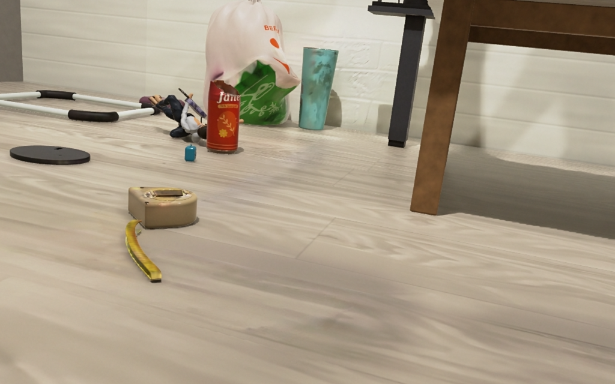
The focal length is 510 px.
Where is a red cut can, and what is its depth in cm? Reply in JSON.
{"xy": [229, 120], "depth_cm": 91.0}
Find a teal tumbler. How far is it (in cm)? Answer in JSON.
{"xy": [318, 69], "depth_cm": 128.9}
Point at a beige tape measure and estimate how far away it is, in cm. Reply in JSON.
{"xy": [156, 209], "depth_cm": 52.1}
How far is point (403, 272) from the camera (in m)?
0.48
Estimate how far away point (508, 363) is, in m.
0.35
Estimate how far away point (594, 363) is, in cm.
36.1
